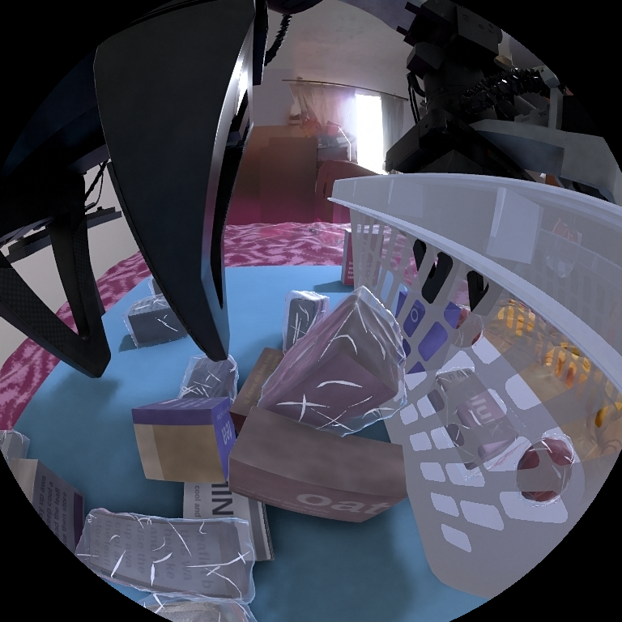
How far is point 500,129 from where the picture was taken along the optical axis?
6.1 cm

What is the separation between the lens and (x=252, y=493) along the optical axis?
0.070 m

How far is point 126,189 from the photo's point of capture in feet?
0.074

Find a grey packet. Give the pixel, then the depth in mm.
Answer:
(198, 548), 42 mm

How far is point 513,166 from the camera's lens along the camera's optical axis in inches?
3.21

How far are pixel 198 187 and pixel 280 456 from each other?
0.240 ft

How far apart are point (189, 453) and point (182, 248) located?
0.251 feet

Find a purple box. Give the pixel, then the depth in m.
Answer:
[206, 429], 0.072 m

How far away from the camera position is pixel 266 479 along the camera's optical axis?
61 millimetres

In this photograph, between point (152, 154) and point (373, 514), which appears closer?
point (152, 154)

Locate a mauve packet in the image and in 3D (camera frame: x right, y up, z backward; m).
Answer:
(349, 370), at (0.010, -0.016, -0.059)

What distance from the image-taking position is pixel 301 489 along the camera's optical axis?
60 mm

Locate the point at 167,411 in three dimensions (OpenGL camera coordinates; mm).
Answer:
(-54, -38, -71)

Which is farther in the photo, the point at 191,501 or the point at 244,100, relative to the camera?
the point at 191,501

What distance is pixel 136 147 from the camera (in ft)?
0.062

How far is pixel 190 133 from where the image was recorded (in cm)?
2.0

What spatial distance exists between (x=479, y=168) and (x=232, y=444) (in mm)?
181

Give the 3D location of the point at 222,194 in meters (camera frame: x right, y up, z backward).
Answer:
(-0.026, 0.034, -0.060)

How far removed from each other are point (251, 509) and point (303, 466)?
0.041 metres
